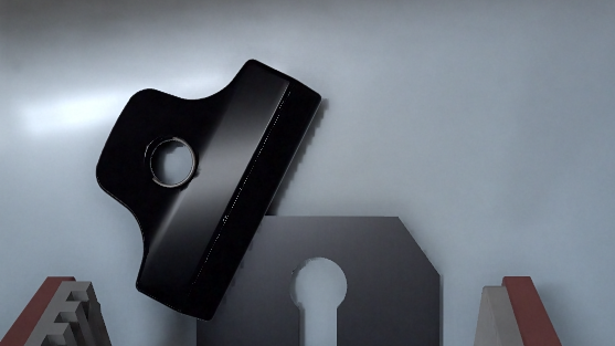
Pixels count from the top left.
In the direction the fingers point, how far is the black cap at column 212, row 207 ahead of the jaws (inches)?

approx. 0.8 in

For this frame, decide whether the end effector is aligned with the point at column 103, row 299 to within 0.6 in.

no

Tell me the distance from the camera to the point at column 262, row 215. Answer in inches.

approx. 4.2 in

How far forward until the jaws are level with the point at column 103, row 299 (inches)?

approx. 0.7 in

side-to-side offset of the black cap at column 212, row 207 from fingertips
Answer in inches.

left: 0.6 in

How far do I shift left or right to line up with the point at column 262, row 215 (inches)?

left: 0.3 in

